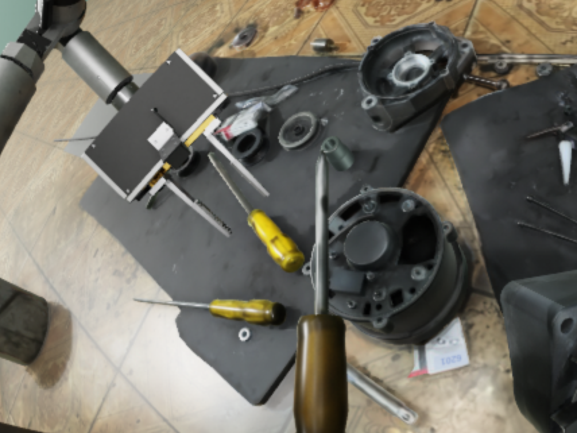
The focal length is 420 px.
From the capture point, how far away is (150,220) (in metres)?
0.702

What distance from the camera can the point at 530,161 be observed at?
38.6 cm

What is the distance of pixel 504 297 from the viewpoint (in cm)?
24.4

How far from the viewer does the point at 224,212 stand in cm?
60.4

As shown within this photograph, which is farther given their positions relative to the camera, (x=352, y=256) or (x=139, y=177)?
(x=139, y=177)

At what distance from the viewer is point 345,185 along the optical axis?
1.656ft

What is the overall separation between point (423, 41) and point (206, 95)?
1.022 feet

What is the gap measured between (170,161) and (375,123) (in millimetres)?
244

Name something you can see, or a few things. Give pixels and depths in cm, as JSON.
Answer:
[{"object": "small white packet", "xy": [454, 356], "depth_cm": 34.5}, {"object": "black alternator housing", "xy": [391, 292], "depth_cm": 32.0}, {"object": "dark green hollow cylinder", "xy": [341, 155], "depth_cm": 49.6}, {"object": "mottled grey-brown cylinder", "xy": [11, 329], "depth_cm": 70.3}, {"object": "amber-brown screwdriver", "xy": [320, 360], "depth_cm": 17.0}]

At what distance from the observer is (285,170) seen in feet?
1.886

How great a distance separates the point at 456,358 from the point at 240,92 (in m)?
0.560

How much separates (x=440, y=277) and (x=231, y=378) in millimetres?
276

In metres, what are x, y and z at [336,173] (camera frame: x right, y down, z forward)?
(0.059, -0.053, 0.522)

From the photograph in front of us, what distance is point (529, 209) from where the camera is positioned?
1.205ft

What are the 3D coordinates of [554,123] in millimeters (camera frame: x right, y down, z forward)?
(285, -98, 385)

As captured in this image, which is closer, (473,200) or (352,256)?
(352,256)

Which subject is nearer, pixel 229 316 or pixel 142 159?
pixel 142 159

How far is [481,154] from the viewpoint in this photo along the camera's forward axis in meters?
0.417
